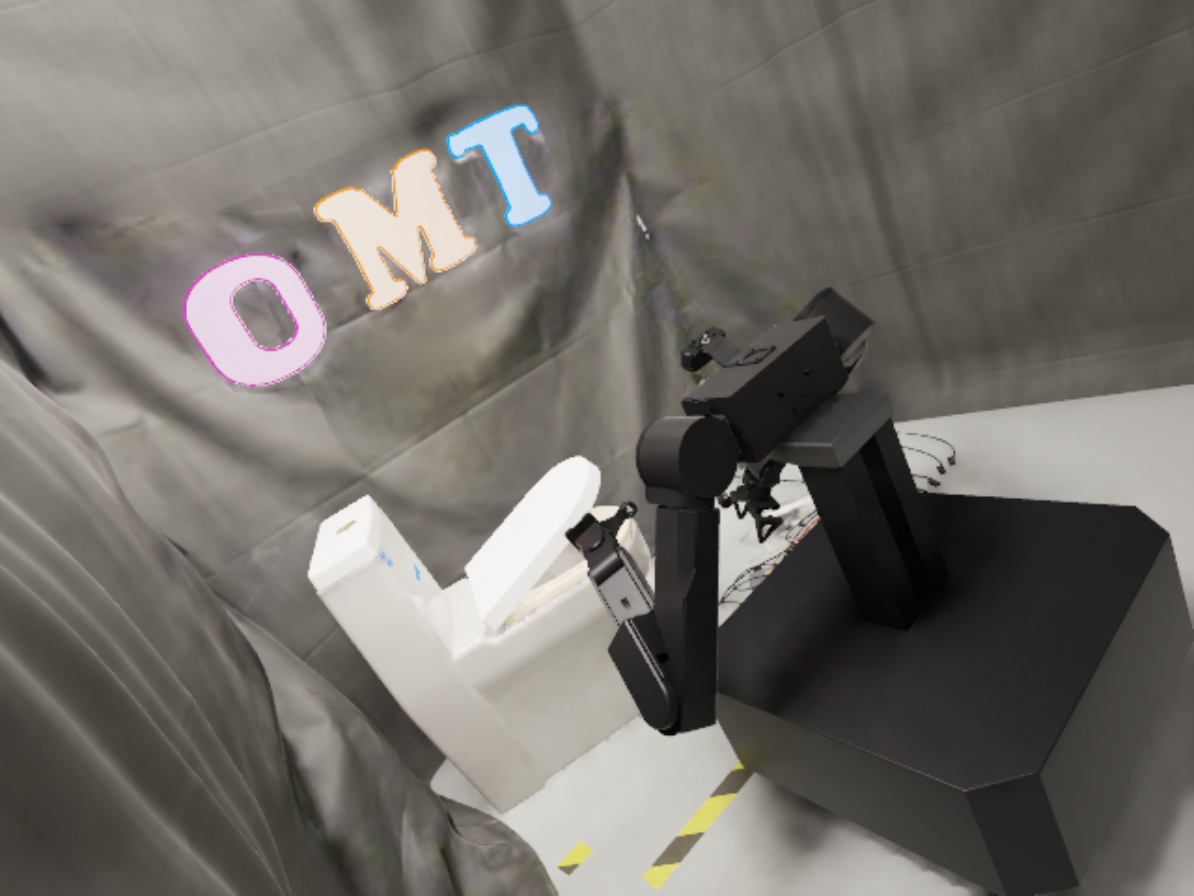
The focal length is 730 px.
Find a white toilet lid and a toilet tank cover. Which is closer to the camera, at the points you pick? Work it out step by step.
White toilet lid: at (560, 503), depth ~ 157.2 cm
Toilet tank cover: at (342, 551), depth ~ 138.7 cm
Depths: 138.7 < 157.2
Closer to the camera: toilet tank cover
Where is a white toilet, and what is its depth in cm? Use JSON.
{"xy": [536, 665], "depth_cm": 154.6}
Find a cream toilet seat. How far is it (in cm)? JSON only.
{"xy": [562, 583], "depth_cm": 152.9}
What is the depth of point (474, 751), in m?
1.538
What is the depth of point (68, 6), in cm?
143.8
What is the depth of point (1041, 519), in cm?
125.4
